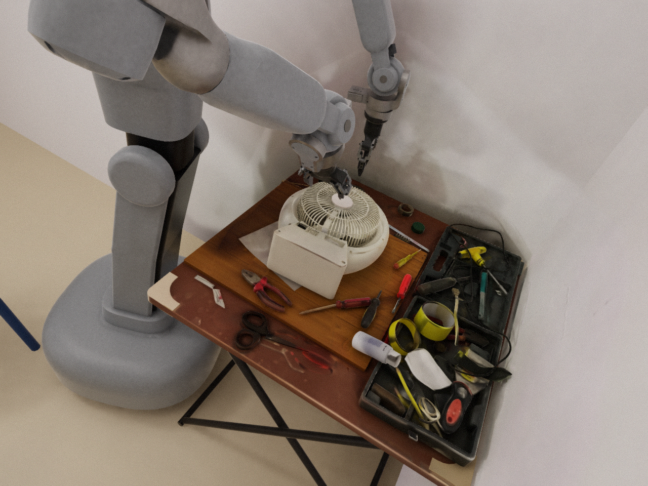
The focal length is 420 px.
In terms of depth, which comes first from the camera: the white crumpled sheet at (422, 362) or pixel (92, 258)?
The white crumpled sheet at (422, 362)
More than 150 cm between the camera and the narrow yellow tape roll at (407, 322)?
No
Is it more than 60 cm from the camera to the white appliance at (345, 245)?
Yes
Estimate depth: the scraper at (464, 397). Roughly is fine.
About 86 cm
